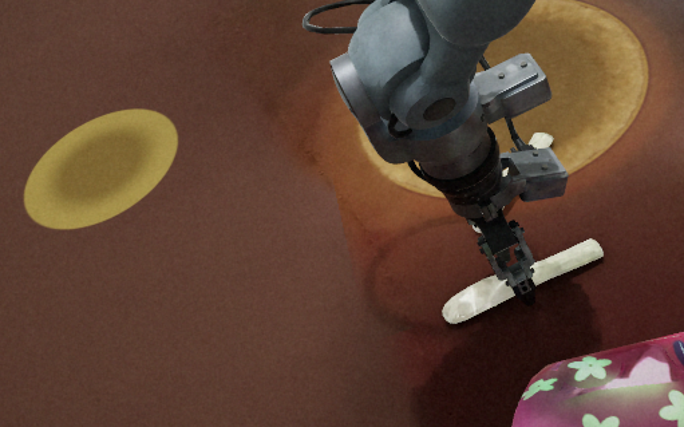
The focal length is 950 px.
The white cutlery packet at x=478, y=297 has a depth from the camera of 92.1 centimeters.
Comparing how far the spot at x=4, y=412 and the spot at x=18, y=216 are from the camera, the farther is the spot at x=18, y=216.
The spot at x=422, y=229 is at a depth of 103.0 centimeters.
In terms of distance to the camera, between the spot at x=201, y=182 and the spot at x=4, y=423 the larger belongs to the spot at x=201, y=182.
In this image, the depth of the spot at x=0, y=403 is roughly 105.5 centimeters.
The range from the camera to the spot at x=16, y=392 is 105.8 centimeters.
